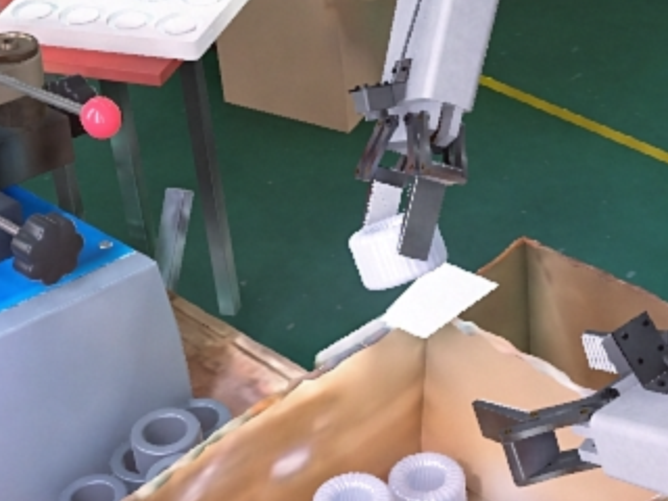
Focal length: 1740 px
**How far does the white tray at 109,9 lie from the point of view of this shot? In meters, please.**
About 2.23 m

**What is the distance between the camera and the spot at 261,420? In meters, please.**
About 1.37 m

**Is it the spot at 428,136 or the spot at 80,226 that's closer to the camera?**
The spot at 428,136

